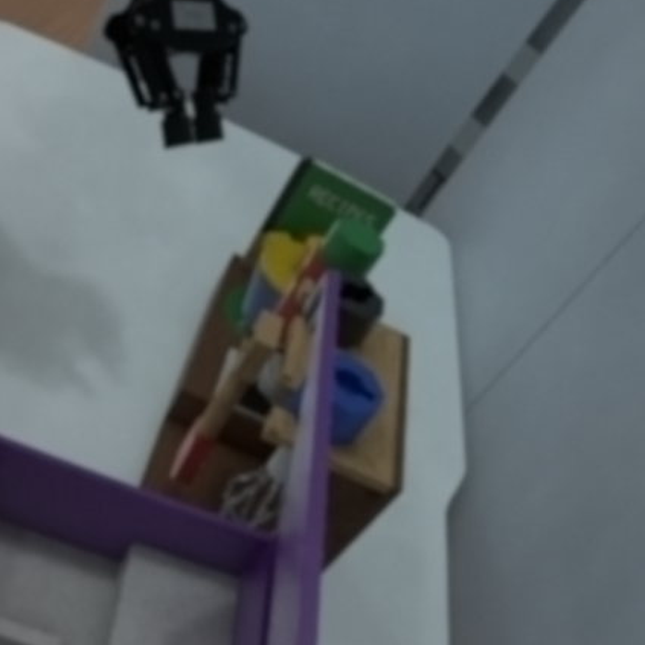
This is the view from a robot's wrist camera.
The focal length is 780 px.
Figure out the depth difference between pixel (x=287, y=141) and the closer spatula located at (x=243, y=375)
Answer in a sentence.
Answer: Pixel (x=287, y=141) is farther from the camera than the spatula located at (x=243, y=375) by 63.5 centimeters.
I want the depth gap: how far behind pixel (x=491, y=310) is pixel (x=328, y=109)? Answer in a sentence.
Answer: Pixel (x=328, y=109) sits deeper in the scene than pixel (x=491, y=310), by 25.2 centimeters.
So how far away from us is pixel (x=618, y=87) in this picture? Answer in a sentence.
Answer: Looking through the camera, pixel (x=618, y=87) is about 68.3 centimeters away.
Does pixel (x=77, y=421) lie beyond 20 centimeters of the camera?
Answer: Yes
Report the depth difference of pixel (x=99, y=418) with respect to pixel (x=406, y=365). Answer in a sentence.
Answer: Seen from the camera, pixel (x=99, y=418) lies further off than pixel (x=406, y=365) by about 6.9 centimeters.
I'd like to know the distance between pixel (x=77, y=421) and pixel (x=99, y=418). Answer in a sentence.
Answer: The 3D distance between pixel (x=77, y=421) and pixel (x=99, y=418) comes to 1.6 centimeters.
